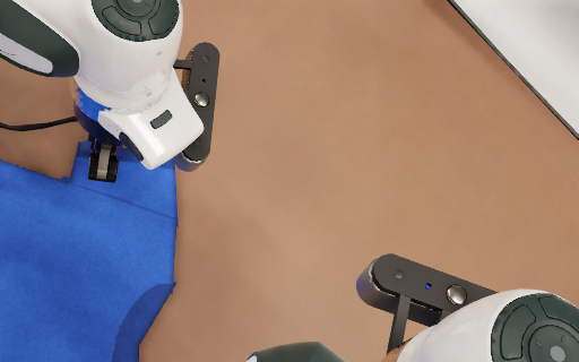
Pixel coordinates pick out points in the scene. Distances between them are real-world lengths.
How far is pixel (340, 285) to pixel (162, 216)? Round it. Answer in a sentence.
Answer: They're about 0.2 m apart.
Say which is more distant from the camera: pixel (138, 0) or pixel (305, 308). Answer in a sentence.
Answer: My answer is pixel (305, 308).
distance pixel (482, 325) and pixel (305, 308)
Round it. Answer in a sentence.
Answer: That's roughly 0.7 m.
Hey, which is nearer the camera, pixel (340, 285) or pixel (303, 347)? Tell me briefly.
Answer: Pixel (303, 347), I think.
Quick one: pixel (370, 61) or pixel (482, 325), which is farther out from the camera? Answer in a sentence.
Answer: Pixel (370, 61) is the farther one.
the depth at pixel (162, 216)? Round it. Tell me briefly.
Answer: 1.2 m.
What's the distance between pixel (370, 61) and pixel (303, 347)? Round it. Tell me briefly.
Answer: Somewhere around 0.8 m.
